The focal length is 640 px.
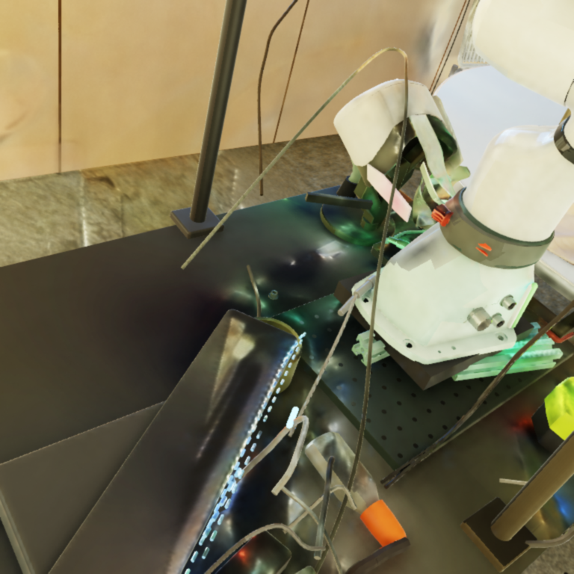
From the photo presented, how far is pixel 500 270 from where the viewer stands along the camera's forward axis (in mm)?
721

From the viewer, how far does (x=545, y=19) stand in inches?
23.30

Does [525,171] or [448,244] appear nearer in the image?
[525,171]

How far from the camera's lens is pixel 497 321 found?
75.7cm

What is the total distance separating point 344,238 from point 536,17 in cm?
43.9

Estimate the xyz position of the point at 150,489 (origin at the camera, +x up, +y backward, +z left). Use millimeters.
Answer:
(-170, -531, 114)

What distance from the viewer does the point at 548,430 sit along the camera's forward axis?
2.421 ft

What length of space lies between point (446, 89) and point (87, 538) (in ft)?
4.709

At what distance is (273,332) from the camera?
70.4 cm

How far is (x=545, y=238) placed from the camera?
71.8cm

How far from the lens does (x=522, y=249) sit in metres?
0.704

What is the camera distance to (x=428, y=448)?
26.87 inches

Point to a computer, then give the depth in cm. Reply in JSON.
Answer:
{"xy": [147, 470], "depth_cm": 54.4}

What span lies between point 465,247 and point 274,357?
0.813ft

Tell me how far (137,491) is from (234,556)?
101mm

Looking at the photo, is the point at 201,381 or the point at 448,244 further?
the point at 448,244

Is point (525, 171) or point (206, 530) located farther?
point (525, 171)

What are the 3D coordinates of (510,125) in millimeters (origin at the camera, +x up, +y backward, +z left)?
(388, -1531, -538)
